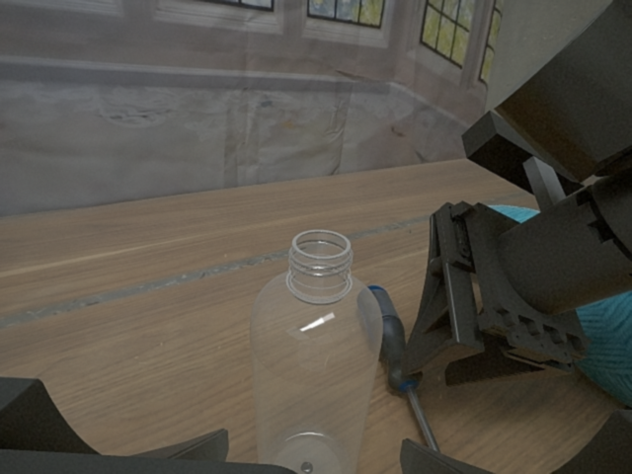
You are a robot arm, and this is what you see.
> Work out how far pixel (176, 307) is from the clear bottle at (327, 308). Answer in a sentence.
The distance is about 10.6 inches.
> Q: distance between pixel (477, 411) and pixel (490, 456)? Tell me briefly.
~1.4 inches
> What distance is there between pixel (475, 449) and pixel (168, 41)? Tell me briefly.
About 23.9 inches, straight-line.
> The clear bottle at (327, 308) vs pixel (176, 307): is the first one farther from the camera? Reply YES or NO.
NO
> Depth comparison between pixel (466, 452) and pixel (168, 41): which is farther? Tell me briefly.
pixel (168, 41)
> Along the viewing direction, how far away is pixel (490, 456)? Tell me briefly.
Roughly 9.2 inches from the viewpoint.
> Work out how far pixel (466, 452) is from pixel (392, 407). Tell me briefly.
Approximately 2.2 inches.
> Find the distance between pixel (477, 411) and the camera. Tell me briefly.
Estimated at 10.4 inches.
